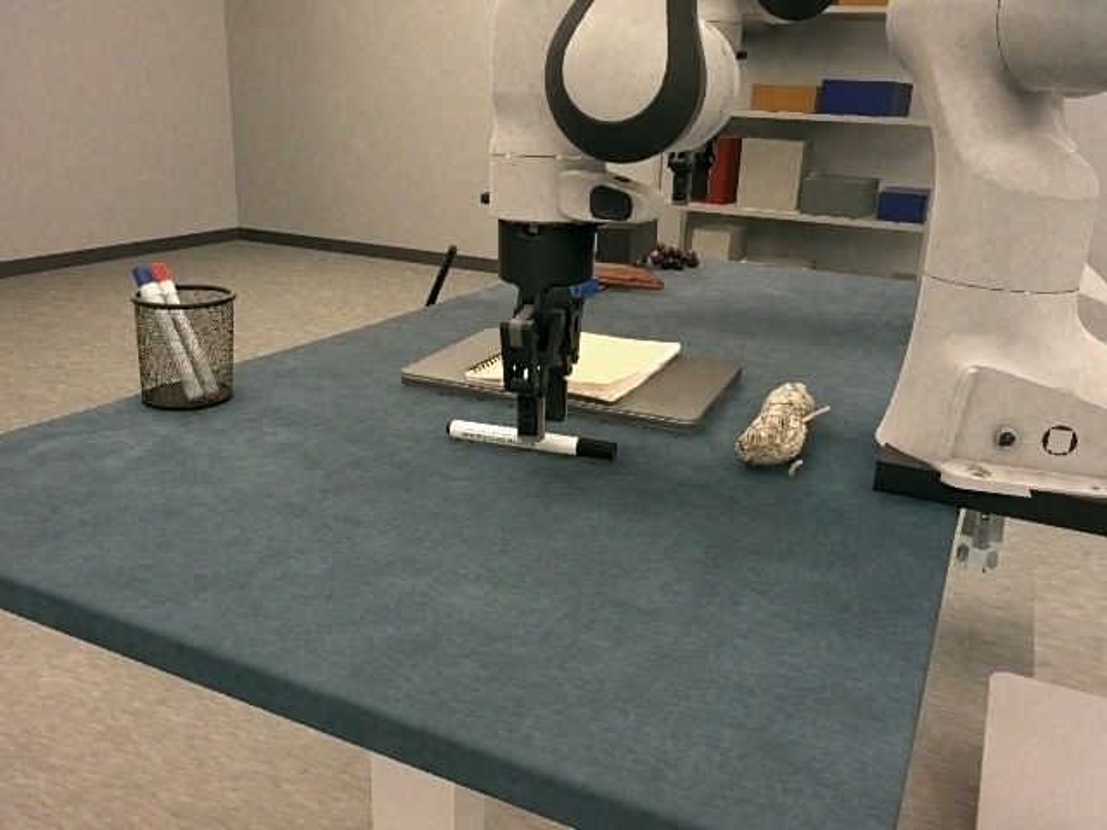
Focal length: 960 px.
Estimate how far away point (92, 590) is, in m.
0.554
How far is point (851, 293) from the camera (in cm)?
150.9
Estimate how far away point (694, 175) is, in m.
1.241
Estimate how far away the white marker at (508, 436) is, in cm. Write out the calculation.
Physical size ~ 11.4 cm
Endpoints: (446, 427), (575, 446)
Apparent size = sqrt((575 - 446)**2 + (446 - 427)**2) = 130 px
Depth = focal length * physical size / apparent size = 960 * 11.4 / 130 = 84.2 cm
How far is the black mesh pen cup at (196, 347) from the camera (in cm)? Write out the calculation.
Physical size ~ 8.7 cm
Endpoints: (137, 347), (233, 347)
Apparent size = 233 - 137 = 96 px
Depth = focal length * physical size / apparent size = 960 * 8.7 / 96 = 87.0 cm
